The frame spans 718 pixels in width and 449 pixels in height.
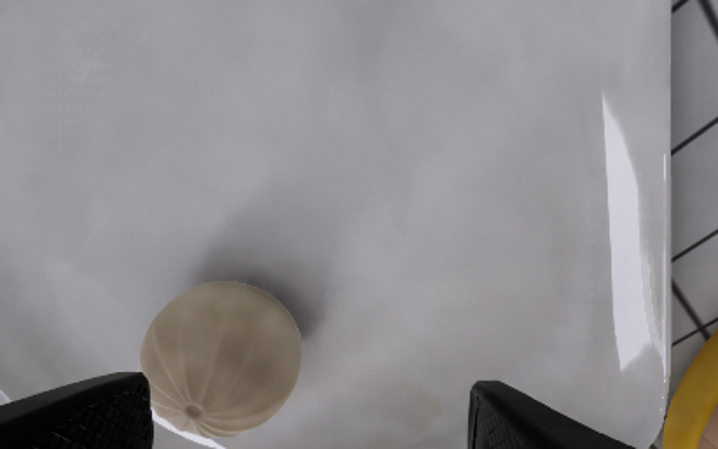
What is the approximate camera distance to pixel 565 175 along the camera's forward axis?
11.5 centimetres

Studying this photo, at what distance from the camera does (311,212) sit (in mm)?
118

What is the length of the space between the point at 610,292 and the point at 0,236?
0.215 meters

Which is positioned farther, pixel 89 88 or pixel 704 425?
pixel 704 425

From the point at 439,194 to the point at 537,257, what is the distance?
0.044 metres

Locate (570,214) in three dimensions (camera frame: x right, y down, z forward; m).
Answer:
(0.071, -0.003, 0.120)

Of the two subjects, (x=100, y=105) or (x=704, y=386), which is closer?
(x=100, y=105)

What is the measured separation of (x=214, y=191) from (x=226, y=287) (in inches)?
1.25

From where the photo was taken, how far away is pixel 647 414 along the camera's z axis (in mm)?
129

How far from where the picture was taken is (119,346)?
139 mm

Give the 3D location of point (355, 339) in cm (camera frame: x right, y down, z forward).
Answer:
(-0.2, 4.6, 13.8)

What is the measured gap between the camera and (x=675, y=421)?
159 mm

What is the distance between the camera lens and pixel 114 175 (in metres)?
0.113

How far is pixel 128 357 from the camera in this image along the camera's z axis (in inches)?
5.53

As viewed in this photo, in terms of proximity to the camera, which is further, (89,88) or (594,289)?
(594,289)

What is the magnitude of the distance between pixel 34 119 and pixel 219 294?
7.8 centimetres

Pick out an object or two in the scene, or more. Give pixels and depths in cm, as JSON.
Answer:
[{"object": "steamed bun", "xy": [219, 331], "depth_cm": 9.8}]

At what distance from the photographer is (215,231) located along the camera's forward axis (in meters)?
0.120
